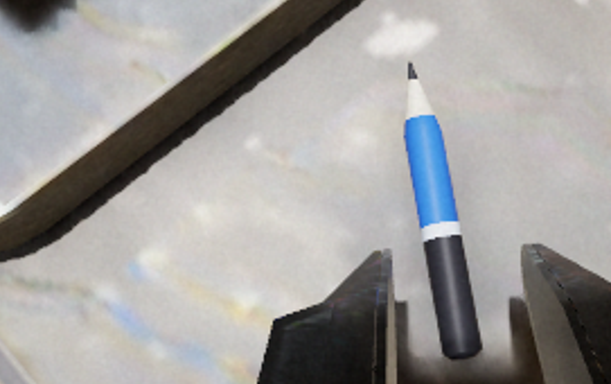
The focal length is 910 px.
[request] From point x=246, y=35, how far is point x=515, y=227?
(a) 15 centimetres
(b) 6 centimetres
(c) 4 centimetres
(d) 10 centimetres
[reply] b
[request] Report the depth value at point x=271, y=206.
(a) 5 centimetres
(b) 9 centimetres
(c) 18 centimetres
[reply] c
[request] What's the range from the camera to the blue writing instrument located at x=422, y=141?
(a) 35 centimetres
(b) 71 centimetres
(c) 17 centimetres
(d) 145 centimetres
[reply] c
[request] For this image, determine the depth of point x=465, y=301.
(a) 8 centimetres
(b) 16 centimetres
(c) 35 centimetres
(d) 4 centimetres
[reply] b
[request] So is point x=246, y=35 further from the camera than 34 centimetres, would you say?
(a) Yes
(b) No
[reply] b
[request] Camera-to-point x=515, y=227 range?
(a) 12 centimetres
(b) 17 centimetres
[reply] b
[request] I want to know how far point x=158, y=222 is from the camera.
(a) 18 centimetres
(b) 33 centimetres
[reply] a
